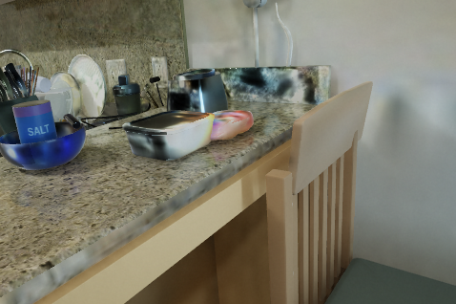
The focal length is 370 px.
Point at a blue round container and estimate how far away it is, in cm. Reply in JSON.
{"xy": [10, 148], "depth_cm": 68.6}
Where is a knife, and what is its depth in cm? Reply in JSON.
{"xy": [9, 68], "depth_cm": 102.7}
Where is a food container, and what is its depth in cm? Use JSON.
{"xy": [191, 126], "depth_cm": 68.9}
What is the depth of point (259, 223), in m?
1.261
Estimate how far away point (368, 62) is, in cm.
91.8
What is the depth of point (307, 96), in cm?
102.5
